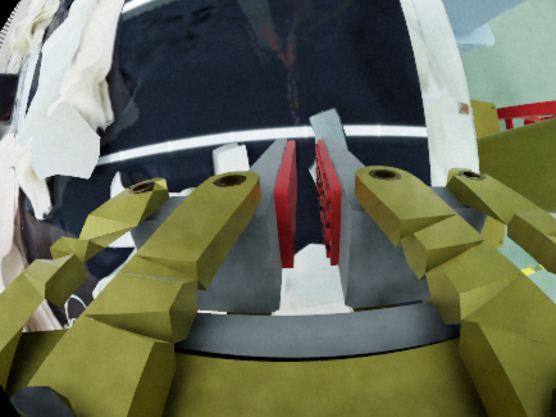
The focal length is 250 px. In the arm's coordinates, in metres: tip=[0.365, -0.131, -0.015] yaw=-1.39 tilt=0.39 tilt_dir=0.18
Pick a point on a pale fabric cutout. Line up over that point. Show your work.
Pale fabric cutout: pixel (51, 145)
Where the gripper would land: (306, 172)
Error right in the picture ~ -0.195 m
Error up in the picture ~ 0.036 m
Picture right, in the arm's axes = (cos(yaw), sin(yaw)) = (cos(-1.39), sin(-1.39)) = (0.180, -0.984)
Picture up, in the arm's axes = (-sin(yaw), cos(yaw)) = (0.984, 0.180)
Move = error right * picture right + error up * picture up = -0.195 * (0.180, -0.984) + 0.036 * (0.984, 0.180) = (0.000, 0.198) m
Goal = tip + move = (0.365, -0.131) + (0.000, 0.198) = (0.365, 0.067) m
Length of the move = sqrt(0.000**2 + 0.198**2) = 0.198 m
Lined up to begin with (within 0.02 m)? 0.198 >= 0.02, so no
